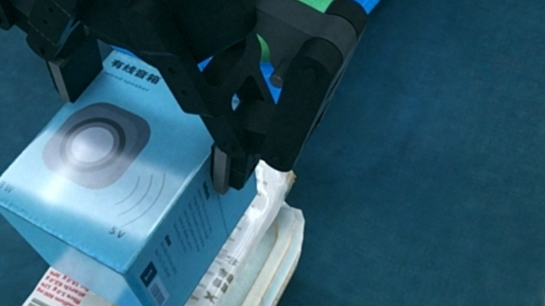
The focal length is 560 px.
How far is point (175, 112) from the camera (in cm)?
23.1
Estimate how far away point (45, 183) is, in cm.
22.0
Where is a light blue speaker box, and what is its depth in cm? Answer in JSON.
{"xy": [73, 190], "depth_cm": 21.6}
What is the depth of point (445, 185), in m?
0.447
